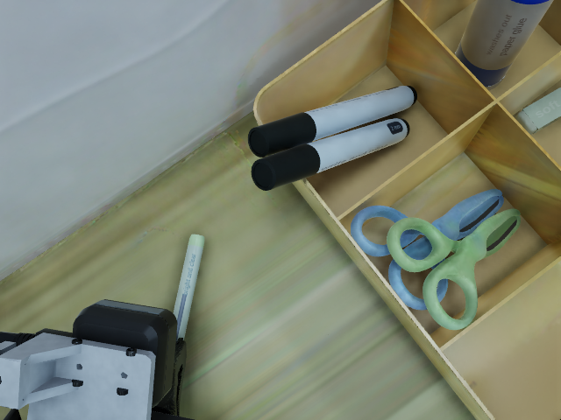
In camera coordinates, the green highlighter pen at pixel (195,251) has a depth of 352 mm.
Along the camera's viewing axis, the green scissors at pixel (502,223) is 323 mm out.
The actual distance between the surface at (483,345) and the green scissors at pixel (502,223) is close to 76 mm.
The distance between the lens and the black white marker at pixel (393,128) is 337 mm.
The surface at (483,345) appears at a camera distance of 328 mm.
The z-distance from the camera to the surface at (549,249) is 311 mm.
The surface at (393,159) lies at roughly 362 mm from the camera.
